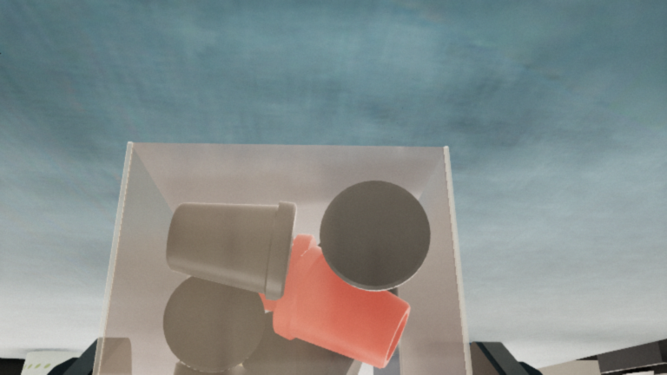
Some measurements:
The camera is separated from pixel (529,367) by 13.4 cm.
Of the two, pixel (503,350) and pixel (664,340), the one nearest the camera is pixel (503,350).
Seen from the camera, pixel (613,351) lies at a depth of 77.8 cm.
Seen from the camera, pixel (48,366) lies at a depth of 48.5 cm.
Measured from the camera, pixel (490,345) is 13.6 cm away.
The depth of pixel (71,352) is 49.8 cm.
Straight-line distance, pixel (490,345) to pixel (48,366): 46.7 cm.
